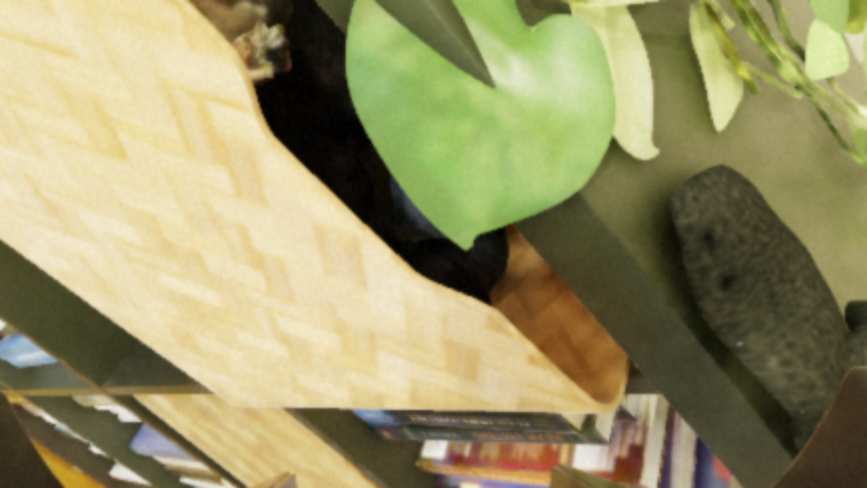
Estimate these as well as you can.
Say how the jaws should travel, in their own frame, to arrive at the point at column 136, row 103. Left 0.104 m, then up 0.039 m, then forward 0.137 m
From the tips of the fingers, how far is it to the light tan container near column 182, row 187? 0.183 m
After a 0.24 m push forward along its pointing axis, is the end effector still shy of the point at column 672, row 273? No
The gripper needs to line up with the point at column 688, row 405; what side-to-side move does that take? Right 0.122 m
If you want to line up with the point at column 672, row 273, is it a left or a right move? Right
